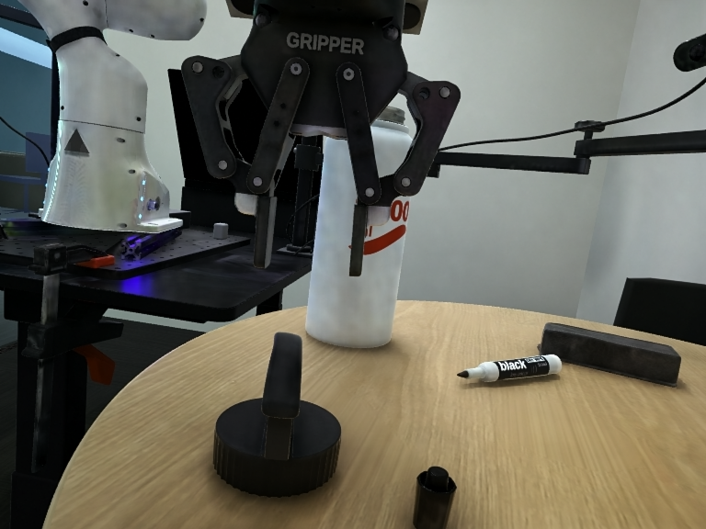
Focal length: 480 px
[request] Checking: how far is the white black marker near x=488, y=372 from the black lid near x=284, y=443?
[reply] 0.235 metres
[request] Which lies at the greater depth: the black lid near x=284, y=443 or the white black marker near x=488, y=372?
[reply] the white black marker
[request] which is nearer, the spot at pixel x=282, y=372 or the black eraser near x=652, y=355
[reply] the spot at pixel x=282, y=372
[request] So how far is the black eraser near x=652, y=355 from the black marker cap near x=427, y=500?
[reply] 0.359 metres
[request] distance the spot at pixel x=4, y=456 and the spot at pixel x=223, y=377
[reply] 1.353 metres
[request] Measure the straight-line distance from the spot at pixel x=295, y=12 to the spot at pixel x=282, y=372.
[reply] 0.170 metres
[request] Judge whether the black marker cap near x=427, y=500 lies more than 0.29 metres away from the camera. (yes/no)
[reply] no
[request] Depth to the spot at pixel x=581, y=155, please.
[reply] 0.666 metres
